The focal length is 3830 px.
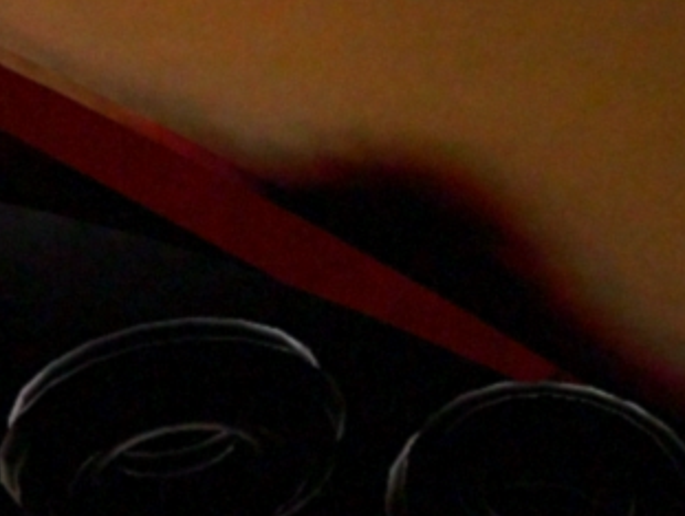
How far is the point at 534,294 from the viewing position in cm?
63.9

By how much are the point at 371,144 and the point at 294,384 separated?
11.7cm

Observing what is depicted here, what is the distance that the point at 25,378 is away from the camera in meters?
0.613

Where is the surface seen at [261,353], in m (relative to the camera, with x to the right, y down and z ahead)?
(-0.012, 0.014, 0.548)

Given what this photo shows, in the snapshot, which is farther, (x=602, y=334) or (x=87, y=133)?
(x=87, y=133)

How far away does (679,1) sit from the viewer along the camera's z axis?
27.51 inches

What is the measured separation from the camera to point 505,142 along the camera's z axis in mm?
665

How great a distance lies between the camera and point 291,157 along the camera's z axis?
657 mm

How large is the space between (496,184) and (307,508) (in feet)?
0.301

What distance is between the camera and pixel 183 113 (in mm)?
663

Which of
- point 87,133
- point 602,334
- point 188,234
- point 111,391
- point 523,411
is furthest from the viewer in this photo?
point 87,133

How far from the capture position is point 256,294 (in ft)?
2.073

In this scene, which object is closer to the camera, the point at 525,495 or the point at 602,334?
the point at 525,495

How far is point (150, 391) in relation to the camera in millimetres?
541

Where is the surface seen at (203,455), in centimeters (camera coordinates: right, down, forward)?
(-2.1, 3.0, 57.6)

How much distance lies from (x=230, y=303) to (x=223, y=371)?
3.34 inches

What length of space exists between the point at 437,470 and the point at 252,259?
32.9cm
